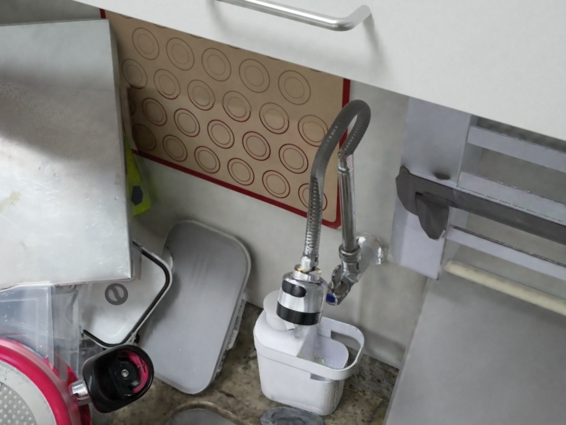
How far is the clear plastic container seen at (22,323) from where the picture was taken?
Approx. 1037 mm.

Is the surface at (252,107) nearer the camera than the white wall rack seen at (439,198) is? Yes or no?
No.

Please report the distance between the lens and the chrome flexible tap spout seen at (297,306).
Approx. 774 mm.

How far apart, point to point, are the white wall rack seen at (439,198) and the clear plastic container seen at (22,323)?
Approx. 598 mm.

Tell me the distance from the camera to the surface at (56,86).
Approx. 1065 mm.

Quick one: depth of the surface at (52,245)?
Approx. 1067 mm.

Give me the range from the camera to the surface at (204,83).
Approx. 1037 mm.

